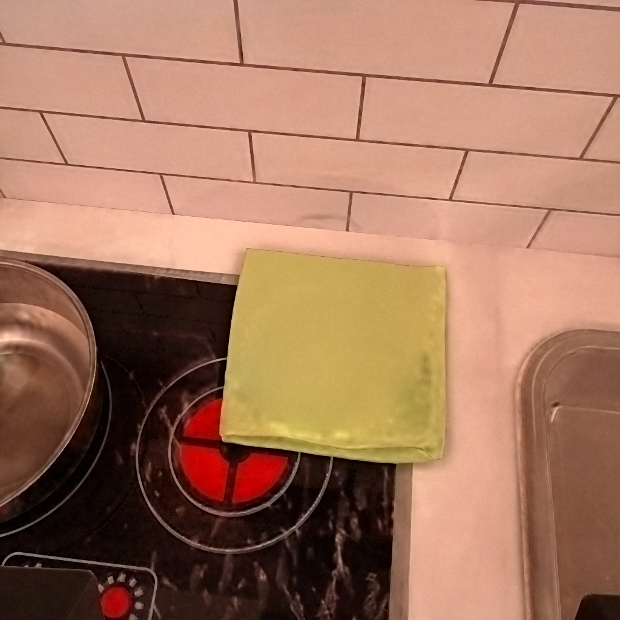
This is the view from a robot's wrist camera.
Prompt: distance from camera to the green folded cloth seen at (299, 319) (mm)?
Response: It's about 312 mm away.

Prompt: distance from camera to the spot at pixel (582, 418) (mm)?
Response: It's about 365 mm away.

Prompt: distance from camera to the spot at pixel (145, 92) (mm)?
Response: It's about 271 mm away.

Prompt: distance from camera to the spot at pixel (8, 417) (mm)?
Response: It's about 291 mm away.

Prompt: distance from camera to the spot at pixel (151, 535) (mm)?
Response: It's about 270 mm away.

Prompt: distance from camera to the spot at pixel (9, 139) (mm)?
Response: It's about 310 mm away.

